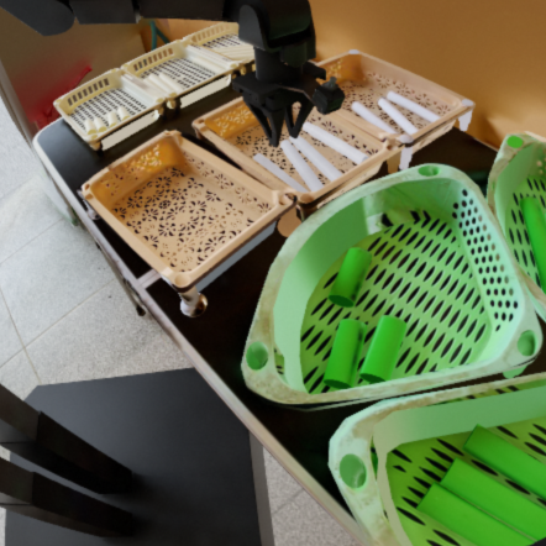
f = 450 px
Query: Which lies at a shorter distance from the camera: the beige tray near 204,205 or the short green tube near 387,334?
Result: short green tube
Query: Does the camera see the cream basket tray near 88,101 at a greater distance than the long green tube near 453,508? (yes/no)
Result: yes
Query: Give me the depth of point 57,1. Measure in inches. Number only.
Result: 16.4
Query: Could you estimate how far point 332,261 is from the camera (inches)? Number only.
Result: 22.0
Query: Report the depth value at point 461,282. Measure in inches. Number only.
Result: 20.3
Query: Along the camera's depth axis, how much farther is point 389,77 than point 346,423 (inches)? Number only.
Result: 16.0
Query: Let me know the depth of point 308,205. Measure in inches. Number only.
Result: 22.0
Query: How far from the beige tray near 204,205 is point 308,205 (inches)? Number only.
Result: 6.9
